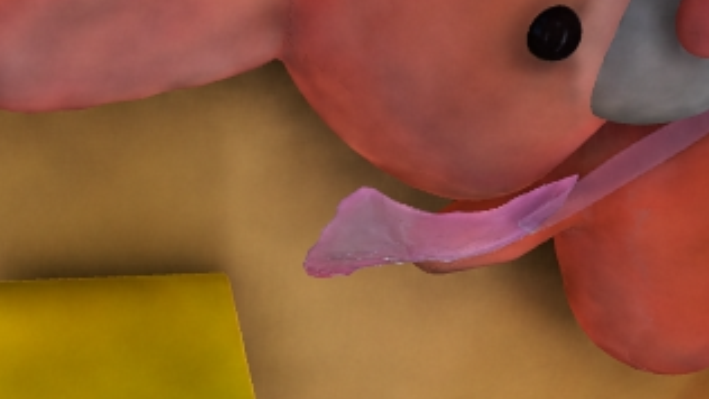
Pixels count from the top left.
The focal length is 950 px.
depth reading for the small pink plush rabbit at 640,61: 70mm.
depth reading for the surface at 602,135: 89mm.
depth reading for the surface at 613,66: 71mm.
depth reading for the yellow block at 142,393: 86mm.
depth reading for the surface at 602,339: 103mm.
